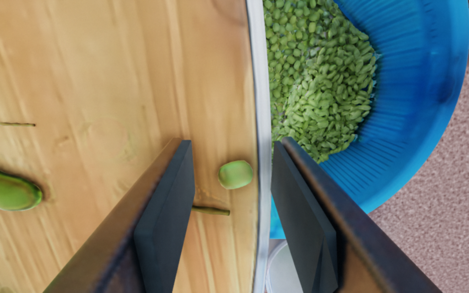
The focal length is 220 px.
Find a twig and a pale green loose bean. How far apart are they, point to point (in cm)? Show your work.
Twig: at (211, 210), depth ≈ 9.1 cm
Pale green loose bean: at (242, 175), depth ≈ 8.1 cm
Gap across the image ≈ 2.1 cm
Depth gap = 9.1 - 8.1 = 1.0 cm
Straight-line distance = √(gap across the image² + depth gap²) = √(2.1² + 1.0²) = 2.3 cm
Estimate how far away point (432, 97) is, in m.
0.28
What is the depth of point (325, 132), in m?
0.38
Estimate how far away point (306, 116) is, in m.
0.38
